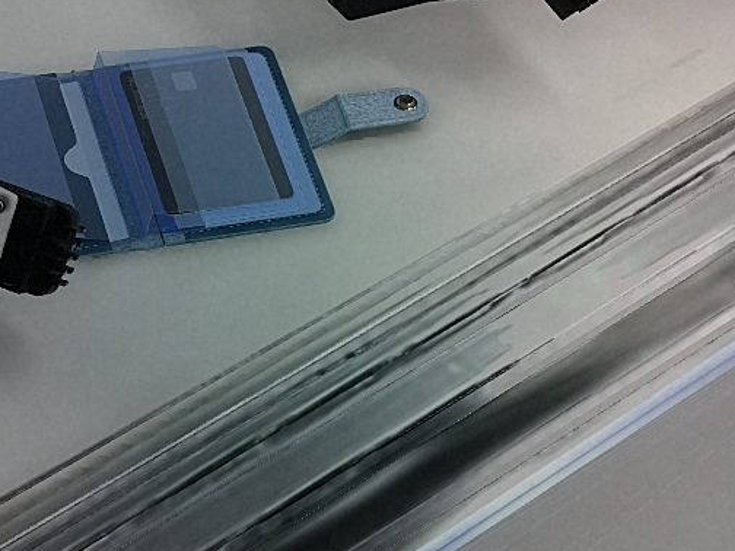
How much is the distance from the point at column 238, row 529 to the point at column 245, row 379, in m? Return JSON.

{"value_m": 0.10}

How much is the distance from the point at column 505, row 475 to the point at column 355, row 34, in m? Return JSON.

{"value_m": 0.26}

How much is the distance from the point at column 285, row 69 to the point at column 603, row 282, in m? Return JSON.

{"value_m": 0.18}

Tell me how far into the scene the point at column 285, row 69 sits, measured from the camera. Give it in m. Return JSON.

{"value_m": 1.42}

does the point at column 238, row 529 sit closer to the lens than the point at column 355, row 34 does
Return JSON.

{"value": true}

